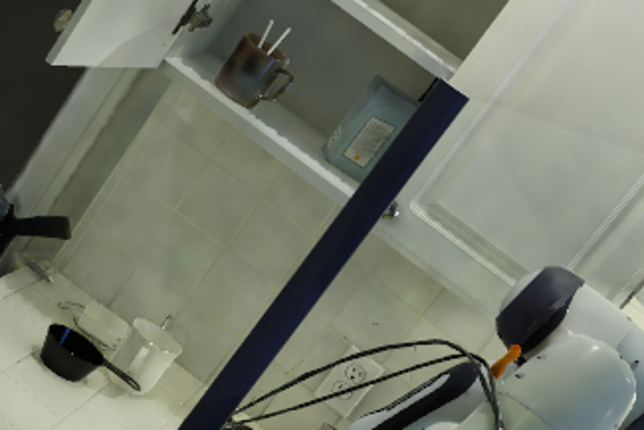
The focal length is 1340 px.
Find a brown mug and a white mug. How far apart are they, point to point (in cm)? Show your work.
Brown mug: pixel (248, 88), depth ≈ 200.7 cm
White mug: pixel (159, 351), depth ≈ 209.3 cm
Difference in the image plane ≈ 41.9 cm
Depth difference = 209.3 - 200.7 = 8.6 cm
Total distance = sqrt(difference in the image plane^2 + depth difference^2) = sqrt(41.9^2 + 8.6^2) = 42.8 cm
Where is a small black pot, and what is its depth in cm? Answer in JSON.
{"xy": [76, 361], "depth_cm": 202.4}
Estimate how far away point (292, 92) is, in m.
2.227
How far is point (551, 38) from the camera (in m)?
1.811
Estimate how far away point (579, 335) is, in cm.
126.9
